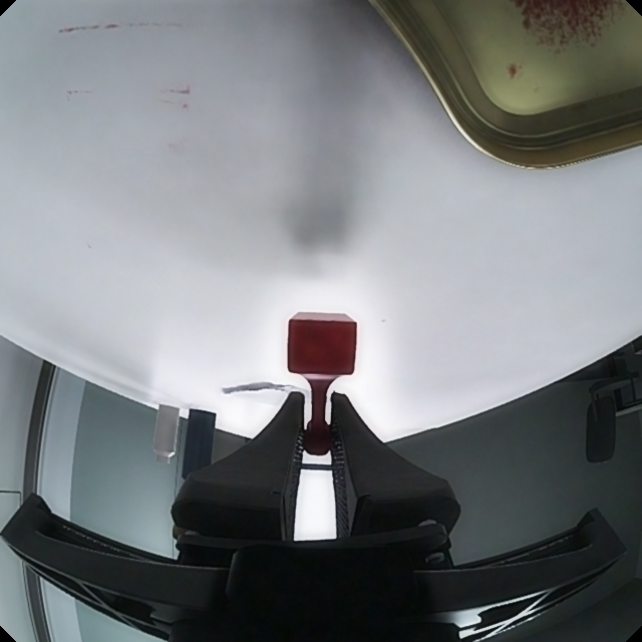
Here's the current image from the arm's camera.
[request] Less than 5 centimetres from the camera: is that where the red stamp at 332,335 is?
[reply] No.
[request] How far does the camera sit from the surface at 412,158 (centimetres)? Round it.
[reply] 7 centimetres.
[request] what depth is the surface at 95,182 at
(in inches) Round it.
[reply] 3 inches.
